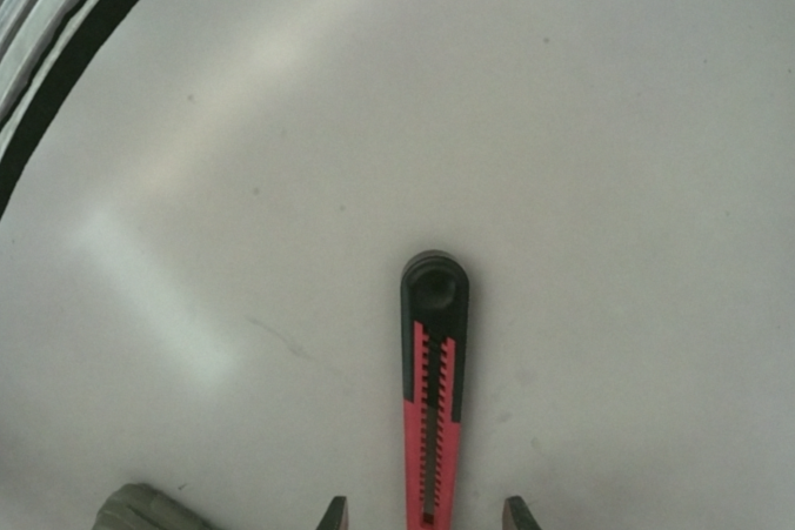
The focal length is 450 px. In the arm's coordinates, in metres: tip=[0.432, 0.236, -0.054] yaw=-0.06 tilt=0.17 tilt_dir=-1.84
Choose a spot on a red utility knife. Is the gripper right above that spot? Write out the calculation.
Red utility knife: at (436, 288)
Going straight down, the gripper lands at: (424, 453)
Error right in the image ≈ 0.003 m
Error up in the image ≈ 0.077 m
Image right, in the arm's axes = (cos(yaw), sin(yaw)) = (cos(-0.06), sin(-0.06)) = (0.998, -0.060)
Image up, in the arm's axes = (-sin(yaw), cos(yaw)) = (0.060, 0.998)
Move = error right × image right + error up × image up = 0.003 × (0.998, -0.060) + 0.077 × (0.060, 0.998) = (0.008, 0.077) m
Goal = tip + move = (0.432, 0.236) + (0.008, 0.077) = (0.440, 0.313) m
Length of the move = √(0.008² + 0.077²) = 0.077 m
Lined up (within 0.02 m)? 0.077 ≥ 0.02, so no
